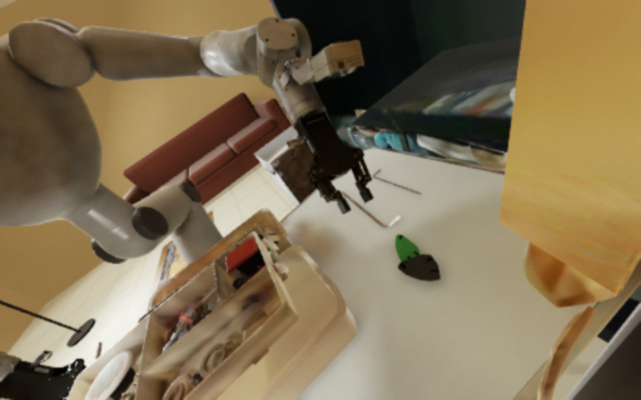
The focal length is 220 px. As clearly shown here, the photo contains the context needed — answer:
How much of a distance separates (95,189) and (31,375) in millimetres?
372

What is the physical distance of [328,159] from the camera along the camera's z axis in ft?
1.042

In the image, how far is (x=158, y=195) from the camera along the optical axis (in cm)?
79.5

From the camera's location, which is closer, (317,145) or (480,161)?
(317,145)

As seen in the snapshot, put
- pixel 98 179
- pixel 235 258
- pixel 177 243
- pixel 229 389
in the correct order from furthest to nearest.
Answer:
pixel 177 243
pixel 98 179
pixel 229 389
pixel 235 258

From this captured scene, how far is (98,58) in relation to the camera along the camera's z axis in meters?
0.453

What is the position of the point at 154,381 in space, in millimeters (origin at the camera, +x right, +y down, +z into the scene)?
(-184, 202, 247)

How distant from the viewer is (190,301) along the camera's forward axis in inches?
12.80

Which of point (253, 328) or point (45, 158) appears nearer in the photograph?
point (253, 328)

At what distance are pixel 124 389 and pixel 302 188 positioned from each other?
2.813 ft

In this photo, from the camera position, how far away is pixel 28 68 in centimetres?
41.6

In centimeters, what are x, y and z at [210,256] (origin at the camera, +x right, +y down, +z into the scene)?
(-28.2, 14.7, 57.3)

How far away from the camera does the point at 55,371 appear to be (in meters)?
0.423

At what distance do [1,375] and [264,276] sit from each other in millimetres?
501

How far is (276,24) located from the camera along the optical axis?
31.9 centimetres

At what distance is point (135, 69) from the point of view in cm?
49.2

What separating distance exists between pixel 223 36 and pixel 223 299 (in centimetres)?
46.7
